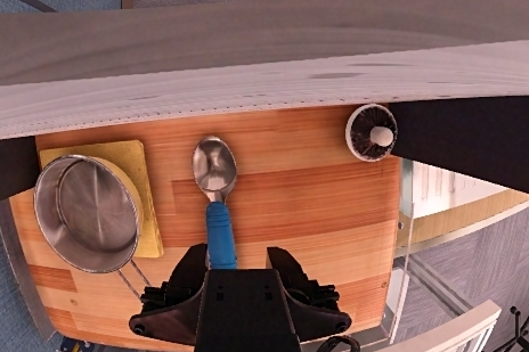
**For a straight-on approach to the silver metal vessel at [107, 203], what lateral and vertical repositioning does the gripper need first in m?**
0.110m left, 0.018m up.

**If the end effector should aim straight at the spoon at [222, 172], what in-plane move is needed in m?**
0.011m left, 0.045m up.

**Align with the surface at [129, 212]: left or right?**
Left.

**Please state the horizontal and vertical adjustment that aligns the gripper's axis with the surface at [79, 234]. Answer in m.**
0.145m left, 0.016m down.

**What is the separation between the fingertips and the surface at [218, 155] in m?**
0.084m.

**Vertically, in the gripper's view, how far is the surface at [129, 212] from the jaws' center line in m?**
0.011m up.

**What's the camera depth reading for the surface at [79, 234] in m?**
0.217m.

